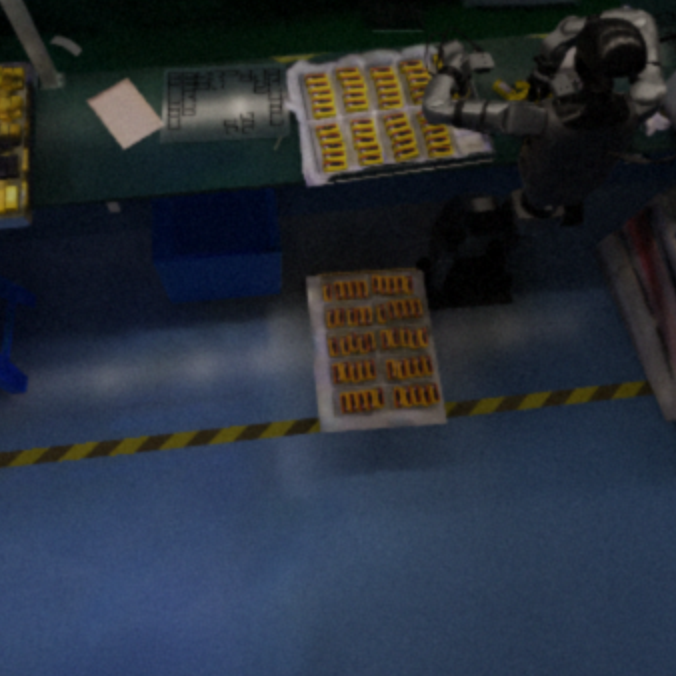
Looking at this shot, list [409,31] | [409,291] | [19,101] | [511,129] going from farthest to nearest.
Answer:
[409,291] > [409,31] > [19,101] > [511,129]

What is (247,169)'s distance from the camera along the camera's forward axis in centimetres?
164.8

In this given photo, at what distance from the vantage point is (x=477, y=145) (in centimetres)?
172.3

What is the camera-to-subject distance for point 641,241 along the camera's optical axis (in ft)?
7.533

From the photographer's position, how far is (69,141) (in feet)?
5.332

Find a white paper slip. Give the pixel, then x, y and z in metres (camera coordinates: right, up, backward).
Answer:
(125, 127), at (-0.569, 0.563, -1.648)

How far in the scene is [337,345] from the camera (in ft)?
6.877

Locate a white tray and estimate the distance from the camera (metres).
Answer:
(373, 59), 1.747 metres

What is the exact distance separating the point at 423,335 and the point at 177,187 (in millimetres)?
931

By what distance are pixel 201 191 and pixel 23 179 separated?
1.460 ft

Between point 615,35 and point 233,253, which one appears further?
point 233,253

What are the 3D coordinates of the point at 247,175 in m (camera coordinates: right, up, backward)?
(-0.236, 0.423, -1.644)

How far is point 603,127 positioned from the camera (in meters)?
1.387

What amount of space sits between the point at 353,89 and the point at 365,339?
78.3cm

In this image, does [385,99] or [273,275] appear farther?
[273,275]

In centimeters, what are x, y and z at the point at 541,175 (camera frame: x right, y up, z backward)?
(46.4, 37.7, -151.0)

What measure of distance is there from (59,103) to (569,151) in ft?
4.264

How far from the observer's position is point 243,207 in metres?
2.433

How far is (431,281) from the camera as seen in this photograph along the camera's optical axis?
234.0 cm
